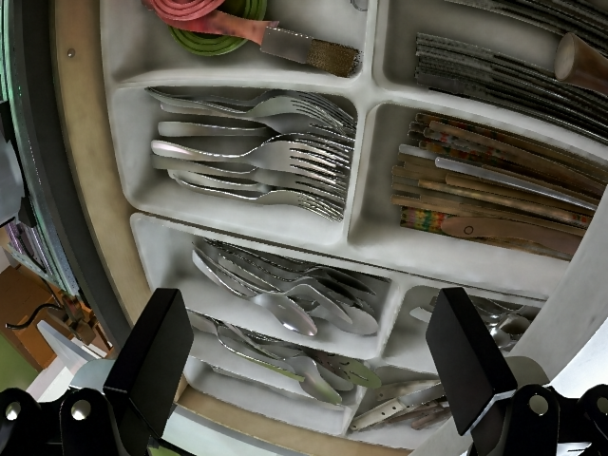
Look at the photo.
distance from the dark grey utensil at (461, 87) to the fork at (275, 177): 0.160 m
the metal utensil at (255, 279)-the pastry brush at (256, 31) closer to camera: The pastry brush
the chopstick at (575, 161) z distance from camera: 0.178 m
